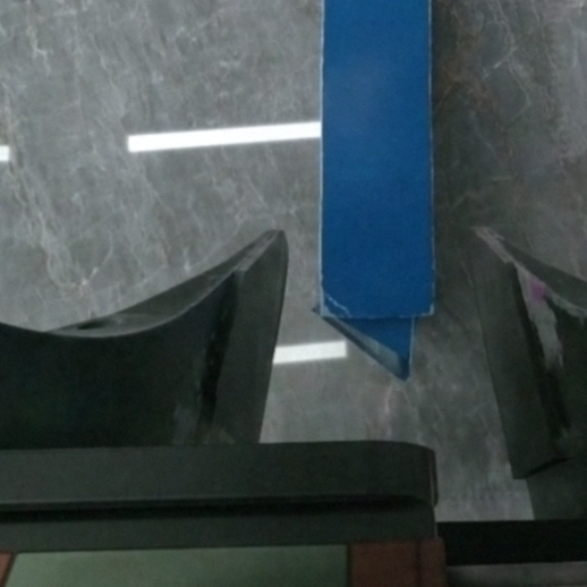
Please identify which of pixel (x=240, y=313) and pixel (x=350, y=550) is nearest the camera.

Pixel (x=350, y=550)

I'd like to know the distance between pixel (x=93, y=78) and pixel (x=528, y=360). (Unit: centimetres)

26.4 cm

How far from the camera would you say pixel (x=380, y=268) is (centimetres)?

13.0 cm

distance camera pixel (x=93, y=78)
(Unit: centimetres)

26.4 cm

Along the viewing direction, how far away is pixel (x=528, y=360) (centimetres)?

9.2 cm

